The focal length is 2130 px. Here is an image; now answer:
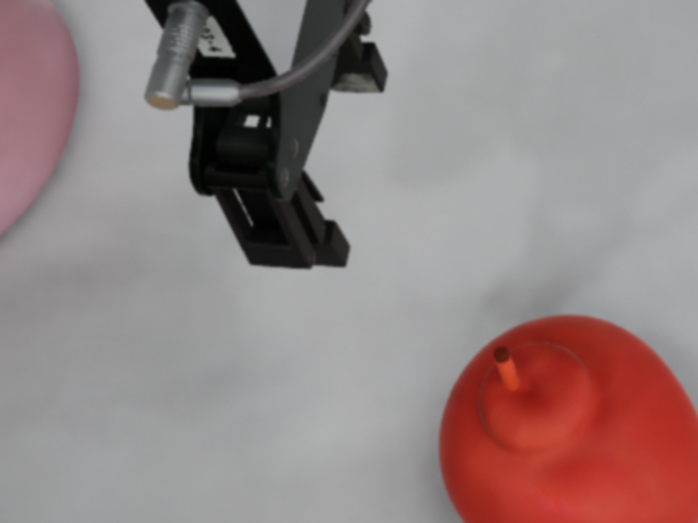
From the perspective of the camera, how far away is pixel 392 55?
2.647 ft

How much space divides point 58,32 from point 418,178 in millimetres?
175

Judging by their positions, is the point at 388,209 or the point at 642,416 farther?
the point at 388,209

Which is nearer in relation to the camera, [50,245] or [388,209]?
[388,209]

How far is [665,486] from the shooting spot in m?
0.636

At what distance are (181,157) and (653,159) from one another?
18.7cm

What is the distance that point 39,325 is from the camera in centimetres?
80.9

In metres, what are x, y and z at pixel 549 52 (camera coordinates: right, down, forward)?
(0.073, -0.076, 0.781)

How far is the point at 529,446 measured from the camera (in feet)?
2.063

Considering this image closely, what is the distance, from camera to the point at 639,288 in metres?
0.724

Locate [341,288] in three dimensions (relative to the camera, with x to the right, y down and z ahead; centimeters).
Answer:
(-0.3, 1.0, 76.7)

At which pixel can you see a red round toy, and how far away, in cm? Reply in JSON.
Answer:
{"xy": [556, 479], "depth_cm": 63.0}

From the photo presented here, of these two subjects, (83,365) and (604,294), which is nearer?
(604,294)

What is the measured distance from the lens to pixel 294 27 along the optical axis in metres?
0.564

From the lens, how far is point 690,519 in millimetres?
647

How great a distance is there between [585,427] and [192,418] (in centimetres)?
18.5

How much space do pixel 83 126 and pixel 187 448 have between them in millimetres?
156

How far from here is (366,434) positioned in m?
0.736
